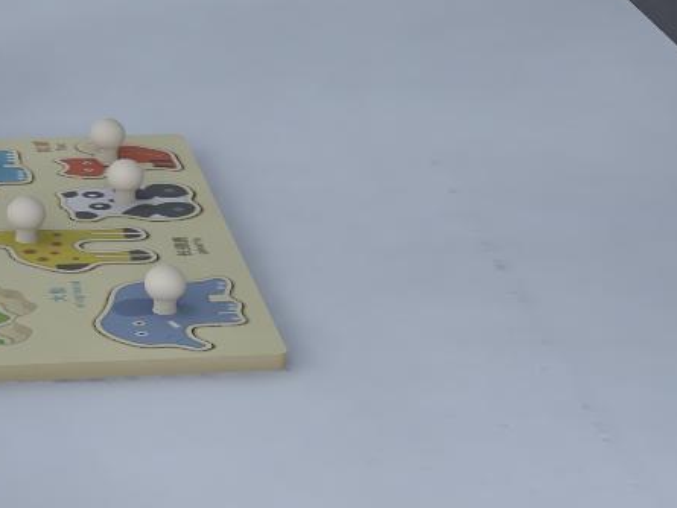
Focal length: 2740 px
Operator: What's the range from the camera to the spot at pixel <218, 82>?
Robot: Roughly 1.095 meters from the viewpoint.
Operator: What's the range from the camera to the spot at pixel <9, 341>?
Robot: Roughly 0.811 meters from the viewpoint.
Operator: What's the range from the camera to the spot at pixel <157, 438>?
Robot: Roughly 0.753 meters from the viewpoint.
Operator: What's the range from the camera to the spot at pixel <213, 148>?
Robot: Roughly 1.011 meters from the viewpoint.
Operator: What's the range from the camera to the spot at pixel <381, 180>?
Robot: Roughly 0.981 meters from the viewpoint.
